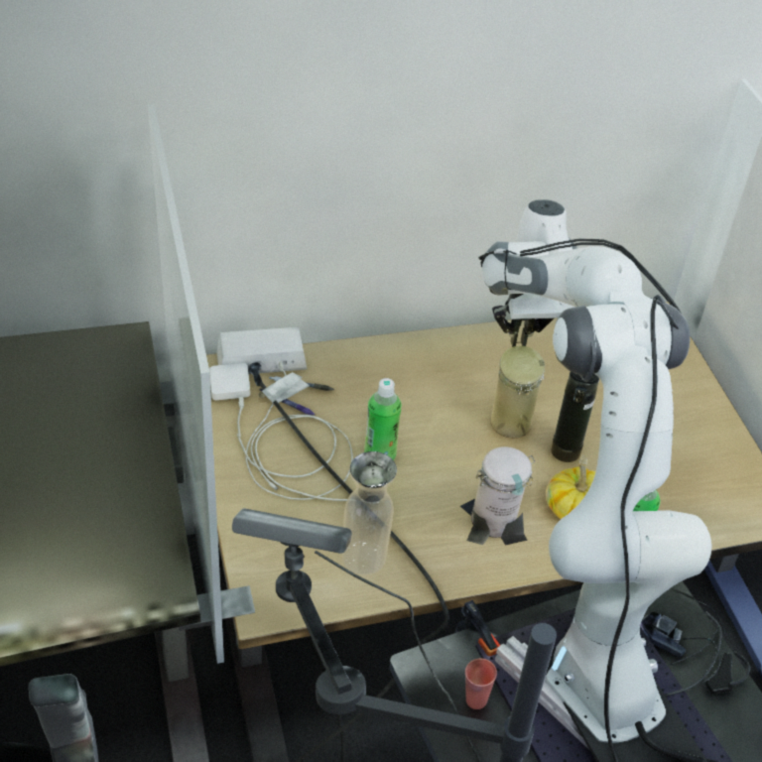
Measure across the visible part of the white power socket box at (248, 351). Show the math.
True size ≈ 18.3 cm
Opposite edges: (217, 354), (302, 348)
Size in pixels = √((302 - 217)² + (354 - 348)²) = 85 px
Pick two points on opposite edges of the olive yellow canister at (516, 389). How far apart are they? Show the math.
True size ≈ 8.5 cm
Opposite edges: (497, 387), (537, 393)
Size in pixels = √((537 - 497)² + (393 - 387)²) = 40 px
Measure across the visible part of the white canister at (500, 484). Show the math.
True size ≈ 15.4 cm
Opposite edges: (486, 520), (516, 449)
Size in pixels = √((516 - 486)² + (520 - 449)²) = 77 px
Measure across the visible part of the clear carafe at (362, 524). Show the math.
True size ≈ 8.8 cm
Opposite edges: (343, 523), (391, 526)
Size in pixels = √((391 - 343)² + (526 - 523)²) = 48 px
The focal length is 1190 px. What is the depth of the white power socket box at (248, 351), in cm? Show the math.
Distance = focal length · true size / size in pixels = 1190 · 18.3 / 85 = 256.2 cm
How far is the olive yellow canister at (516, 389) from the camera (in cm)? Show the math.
Distance = focal length · true size / size in pixels = 1190 · 8.5 / 40 = 252.9 cm
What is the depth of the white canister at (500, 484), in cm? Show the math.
Distance = focal length · true size / size in pixels = 1190 · 15.4 / 77 = 238.0 cm
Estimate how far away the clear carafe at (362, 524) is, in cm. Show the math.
Distance = focal length · true size / size in pixels = 1190 · 8.8 / 48 = 218.2 cm
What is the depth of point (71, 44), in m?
2.117
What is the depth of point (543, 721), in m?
2.048
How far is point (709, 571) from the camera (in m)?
3.240
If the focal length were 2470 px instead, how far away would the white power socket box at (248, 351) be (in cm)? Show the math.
Distance = focal length · true size / size in pixels = 2470 · 18.3 / 85 = 531.8 cm
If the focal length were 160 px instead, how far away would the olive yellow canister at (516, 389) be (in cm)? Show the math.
Distance = focal length · true size / size in pixels = 160 · 8.5 / 40 = 34.0 cm
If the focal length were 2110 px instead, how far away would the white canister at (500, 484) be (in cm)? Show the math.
Distance = focal length · true size / size in pixels = 2110 · 15.4 / 77 = 422.0 cm
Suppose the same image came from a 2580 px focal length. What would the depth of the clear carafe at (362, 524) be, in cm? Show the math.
Distance = focal length · true size / size in pixels = 2580 · 8.8 / 48 = 473.0 cm
